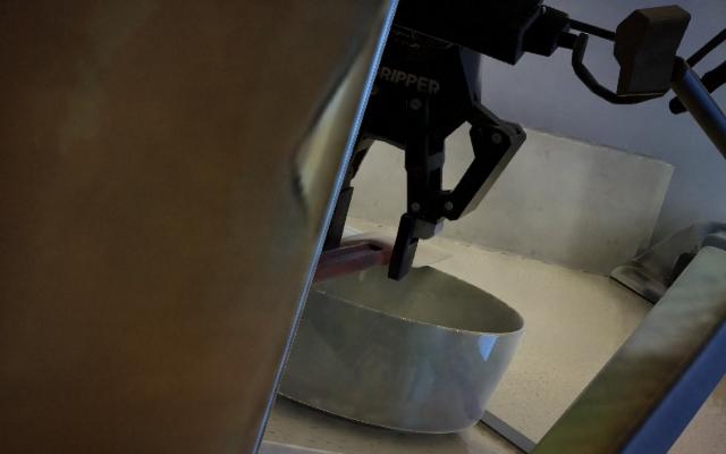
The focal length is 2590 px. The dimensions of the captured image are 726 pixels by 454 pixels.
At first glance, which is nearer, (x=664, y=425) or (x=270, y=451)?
(x=664, y=425)

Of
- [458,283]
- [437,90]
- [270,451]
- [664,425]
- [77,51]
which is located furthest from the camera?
[458,283]

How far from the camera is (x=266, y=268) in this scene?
102.2 centimetres

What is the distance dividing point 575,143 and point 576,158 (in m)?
0.012

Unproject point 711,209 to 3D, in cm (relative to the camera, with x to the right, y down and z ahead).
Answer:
(28.9, -1.5, 214.3)

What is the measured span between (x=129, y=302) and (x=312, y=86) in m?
0.110

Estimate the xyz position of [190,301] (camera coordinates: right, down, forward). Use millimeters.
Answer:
(-67, 29, 1007)

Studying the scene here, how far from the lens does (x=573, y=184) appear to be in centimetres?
206.0

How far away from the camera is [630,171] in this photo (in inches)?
81.82

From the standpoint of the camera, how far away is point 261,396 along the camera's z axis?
40.94 inches

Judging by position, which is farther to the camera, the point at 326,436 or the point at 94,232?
the point at 326,436

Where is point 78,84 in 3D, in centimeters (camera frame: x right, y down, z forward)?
(-10.5, -5.2, 95.3)

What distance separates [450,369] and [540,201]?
2.324 ft

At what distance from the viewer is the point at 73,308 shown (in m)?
0.981

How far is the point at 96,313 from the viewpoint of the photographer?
987 millimetres

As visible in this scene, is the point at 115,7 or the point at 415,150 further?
the point at 415,150

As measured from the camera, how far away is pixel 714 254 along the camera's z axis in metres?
0.669

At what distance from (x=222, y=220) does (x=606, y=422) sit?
42.8 cm

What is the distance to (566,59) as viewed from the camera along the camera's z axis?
6.716 feet

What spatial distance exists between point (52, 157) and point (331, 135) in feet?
0.395

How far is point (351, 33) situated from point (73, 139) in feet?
0.401

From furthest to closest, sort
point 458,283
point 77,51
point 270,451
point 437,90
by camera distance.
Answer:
point 458,283, point 437,90, point 270,451, point 77,51

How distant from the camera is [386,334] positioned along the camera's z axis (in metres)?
1.337
